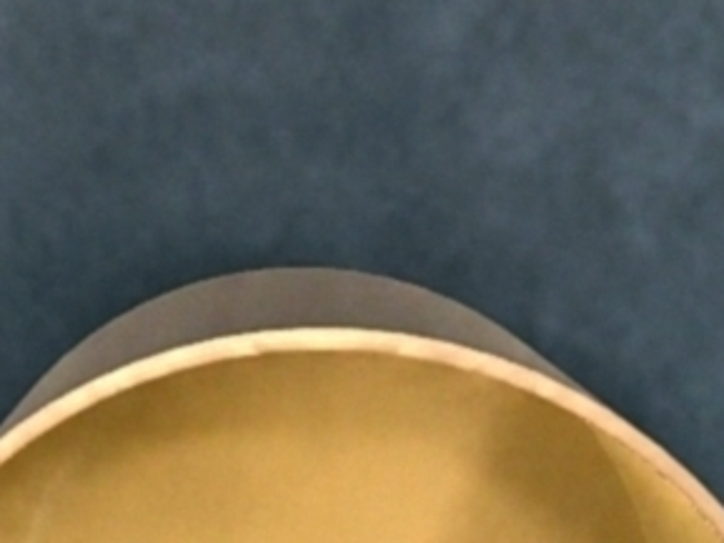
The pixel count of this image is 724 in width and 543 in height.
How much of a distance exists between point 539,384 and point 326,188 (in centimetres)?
4.4

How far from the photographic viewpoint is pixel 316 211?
11.0 cm

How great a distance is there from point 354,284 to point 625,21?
3.5cm

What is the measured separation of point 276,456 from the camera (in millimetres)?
106

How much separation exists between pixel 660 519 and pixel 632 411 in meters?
0.021

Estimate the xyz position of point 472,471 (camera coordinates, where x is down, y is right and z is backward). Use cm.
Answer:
(1.6, 0.9, -10.7)

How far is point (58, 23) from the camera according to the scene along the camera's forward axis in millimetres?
107

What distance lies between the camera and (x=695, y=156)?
112 millimetres

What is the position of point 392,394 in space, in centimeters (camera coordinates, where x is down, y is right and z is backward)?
(1.0, 0.2, -10.6)

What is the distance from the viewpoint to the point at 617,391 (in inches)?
4.47

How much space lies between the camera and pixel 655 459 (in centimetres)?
7.1

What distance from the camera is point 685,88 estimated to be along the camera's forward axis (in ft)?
0.366

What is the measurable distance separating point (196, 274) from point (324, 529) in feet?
0.078

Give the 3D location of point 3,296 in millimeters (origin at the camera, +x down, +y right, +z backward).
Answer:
(2, -30, -108)

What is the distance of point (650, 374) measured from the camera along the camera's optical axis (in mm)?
114

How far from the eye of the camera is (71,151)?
0.108m
